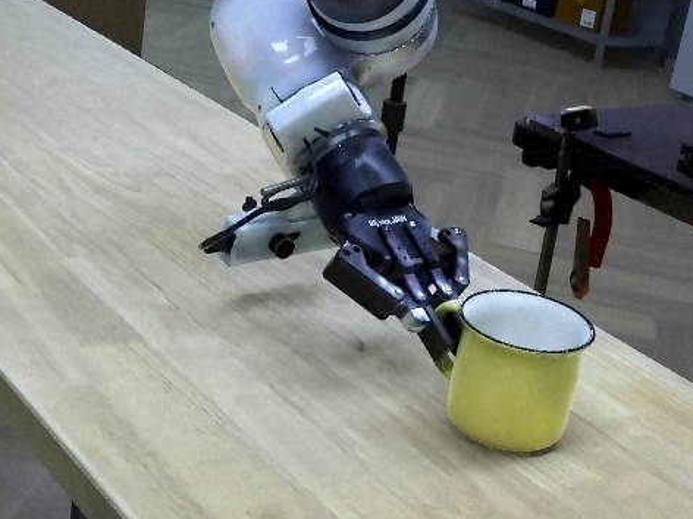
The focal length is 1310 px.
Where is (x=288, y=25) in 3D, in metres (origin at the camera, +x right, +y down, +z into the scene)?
(-0.046, -0.184, 1.033)

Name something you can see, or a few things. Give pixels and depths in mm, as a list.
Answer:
- yellow mug [532,373]: 883 mm

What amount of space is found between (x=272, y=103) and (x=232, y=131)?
1.742 ft

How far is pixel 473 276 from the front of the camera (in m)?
1.220

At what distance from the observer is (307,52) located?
3.373 feet

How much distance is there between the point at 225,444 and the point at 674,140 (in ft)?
2.718

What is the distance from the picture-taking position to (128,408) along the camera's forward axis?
0.893 m

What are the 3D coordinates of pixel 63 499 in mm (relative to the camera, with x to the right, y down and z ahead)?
(-435, 370, 2011)

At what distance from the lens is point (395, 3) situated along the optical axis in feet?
3.206

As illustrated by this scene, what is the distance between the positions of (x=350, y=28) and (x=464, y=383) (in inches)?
11.42

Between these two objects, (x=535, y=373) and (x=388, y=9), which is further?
(x=388, y=9)

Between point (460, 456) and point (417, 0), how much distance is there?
350mm

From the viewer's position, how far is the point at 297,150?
39.07 inches

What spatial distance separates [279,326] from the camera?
41.49 inches

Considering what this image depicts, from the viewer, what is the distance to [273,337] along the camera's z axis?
103.2 cm

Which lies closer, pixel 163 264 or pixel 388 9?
pixel 388 9

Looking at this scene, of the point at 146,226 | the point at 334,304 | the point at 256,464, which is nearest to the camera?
the point at 256,464

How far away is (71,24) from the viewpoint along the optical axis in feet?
6.325
